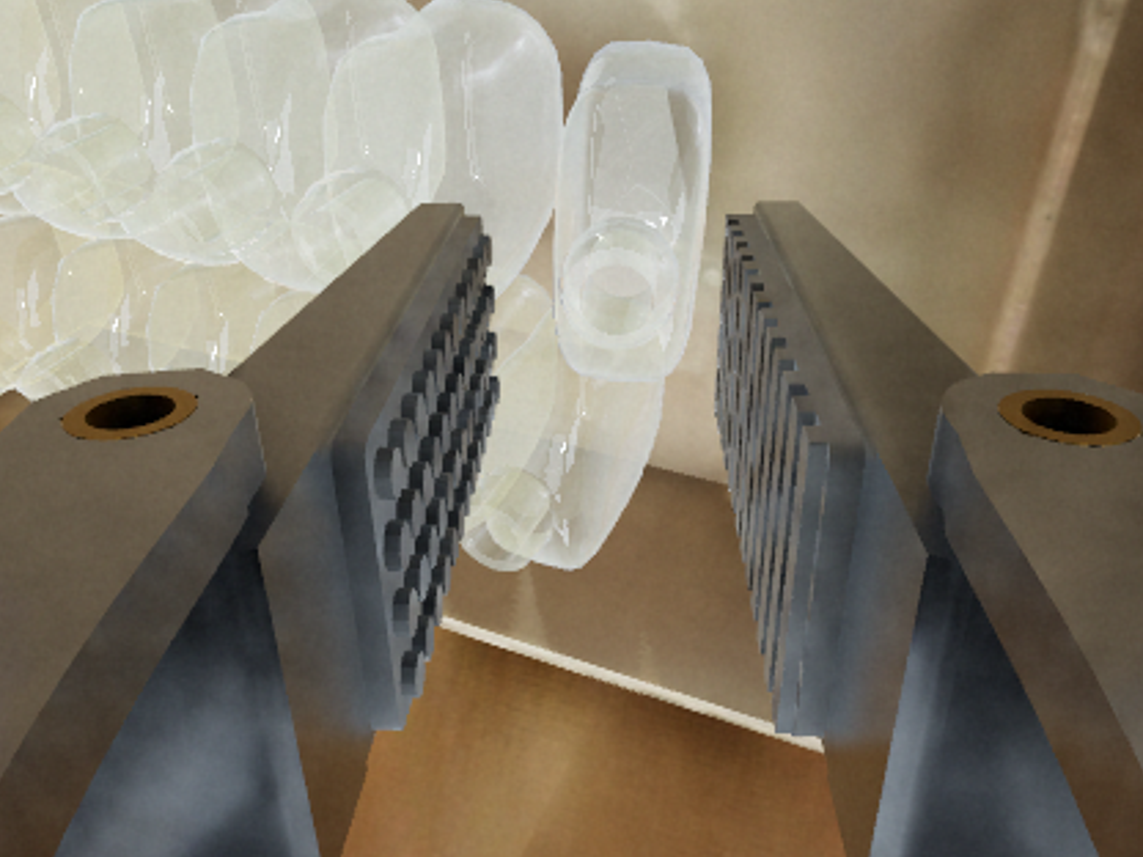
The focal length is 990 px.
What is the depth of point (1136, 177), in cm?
11.9
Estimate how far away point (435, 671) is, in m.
0.159
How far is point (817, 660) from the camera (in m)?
0.062
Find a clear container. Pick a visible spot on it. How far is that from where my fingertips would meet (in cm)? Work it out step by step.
Where the fingertips would meet: at (607, 320), depth ~ 10.5 cm
Clear container: at (625, 262), depth ~ 10.2 cm
Forward = object depth - fingertip depth = 10.2 - 10.5 = -0.3 cm
Right of the fingertips ~ 0.2 cm
Down from the fingertips ~ -0.5 cm
Distance = sqrt(forward**2 + right**2 + down**2) = sqrt((-0.3)**2 + 0.2**2 + (-0.5)**2) = 0.6 cm
